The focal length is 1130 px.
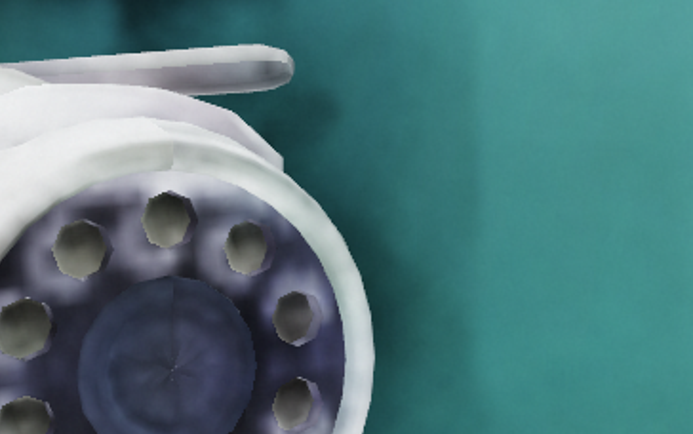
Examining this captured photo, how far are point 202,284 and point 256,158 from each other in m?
0.017

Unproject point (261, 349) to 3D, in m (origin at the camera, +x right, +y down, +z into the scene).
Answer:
(-0.011, 0.017, 0.143)

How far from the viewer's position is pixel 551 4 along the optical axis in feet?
0.544

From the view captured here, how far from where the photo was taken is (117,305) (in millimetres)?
133

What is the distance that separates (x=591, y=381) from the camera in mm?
157

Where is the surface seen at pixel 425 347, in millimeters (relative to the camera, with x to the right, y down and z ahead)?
(12, 20, 174)

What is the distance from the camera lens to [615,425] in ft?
0.506

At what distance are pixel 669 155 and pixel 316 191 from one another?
0.062m

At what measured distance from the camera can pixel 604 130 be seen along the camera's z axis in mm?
159

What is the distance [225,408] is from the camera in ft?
0.458

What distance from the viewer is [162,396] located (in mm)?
136

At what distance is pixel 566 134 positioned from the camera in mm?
162

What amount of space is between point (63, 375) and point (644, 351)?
0.076 m

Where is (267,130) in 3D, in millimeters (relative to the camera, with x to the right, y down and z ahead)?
(-14, -15, 199)

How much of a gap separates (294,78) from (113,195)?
0.223ft

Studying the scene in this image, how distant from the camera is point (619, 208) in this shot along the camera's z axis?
156 mm

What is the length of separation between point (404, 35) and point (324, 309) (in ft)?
0.181
